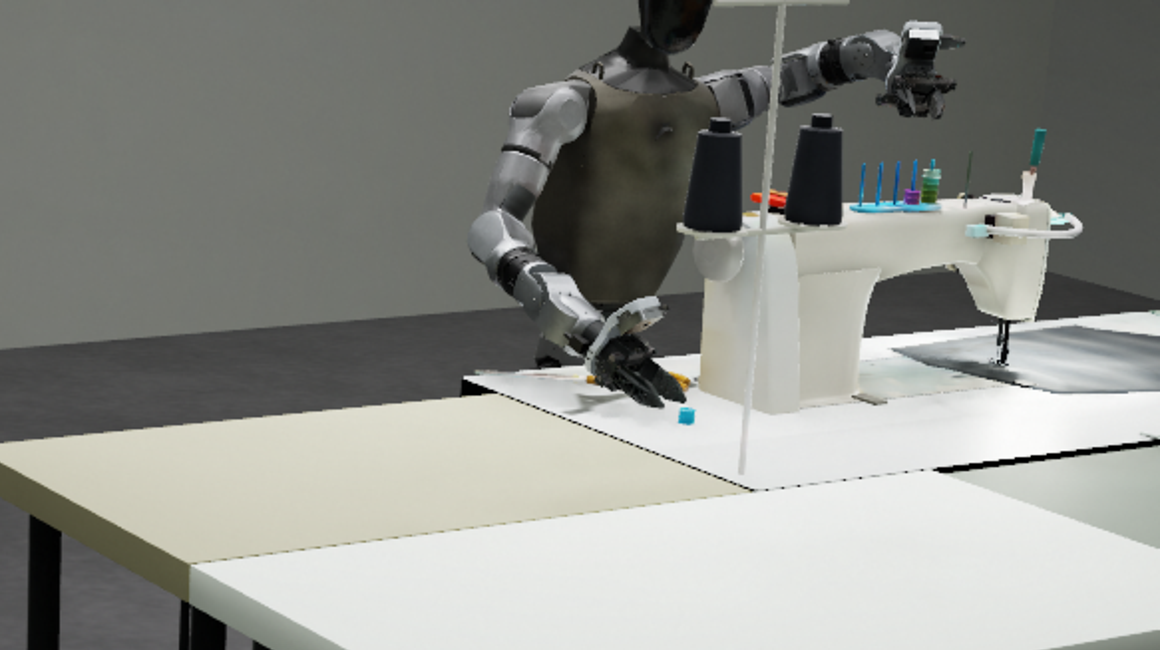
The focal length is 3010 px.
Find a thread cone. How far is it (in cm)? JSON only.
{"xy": [705, 191], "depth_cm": 316.0}
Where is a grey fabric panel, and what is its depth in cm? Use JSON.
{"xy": [1073, 346], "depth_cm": 405.7}
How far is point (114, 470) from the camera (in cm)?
319.6
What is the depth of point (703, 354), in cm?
368.5
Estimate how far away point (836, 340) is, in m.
3.68
